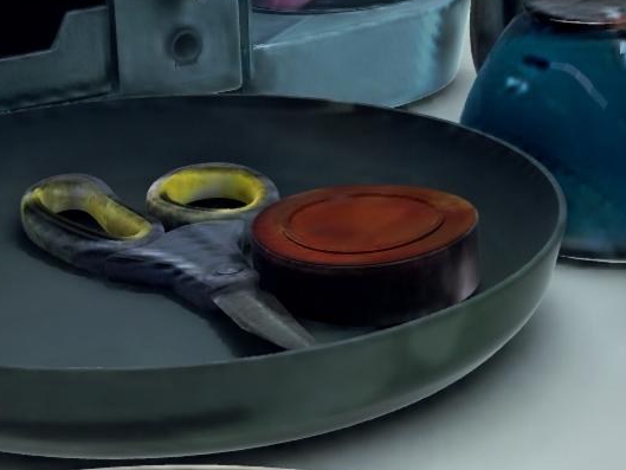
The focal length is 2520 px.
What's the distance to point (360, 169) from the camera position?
87.0 cm.
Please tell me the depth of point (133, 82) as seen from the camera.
90.6 cm.
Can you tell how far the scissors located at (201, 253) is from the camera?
79.5 cm.
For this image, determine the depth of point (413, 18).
97.1 cm.
